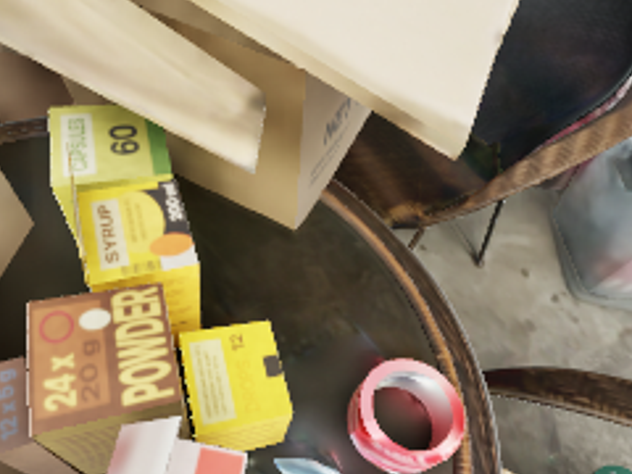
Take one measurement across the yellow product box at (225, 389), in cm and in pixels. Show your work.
Actual size ≈ 7.8 cm
Opposite edges: (190, 395), (283, 380)
Size in pixels = √((283 − 190)² + (395 − 380)²) = 94 px
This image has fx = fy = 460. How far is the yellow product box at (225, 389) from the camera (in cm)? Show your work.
Depth = focal length × actual size ÷ size in pixels = 460 × 7.8 ÷ 94 = 38.2 cm
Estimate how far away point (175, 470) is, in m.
0.241
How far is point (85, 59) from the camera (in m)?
0.280
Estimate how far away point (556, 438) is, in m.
1.218
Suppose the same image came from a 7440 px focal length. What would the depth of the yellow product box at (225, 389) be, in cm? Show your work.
Depth = focal length × actual size ÷ size in pixels = 7440 × 7.8 ÷ 94 = 617.4 cm
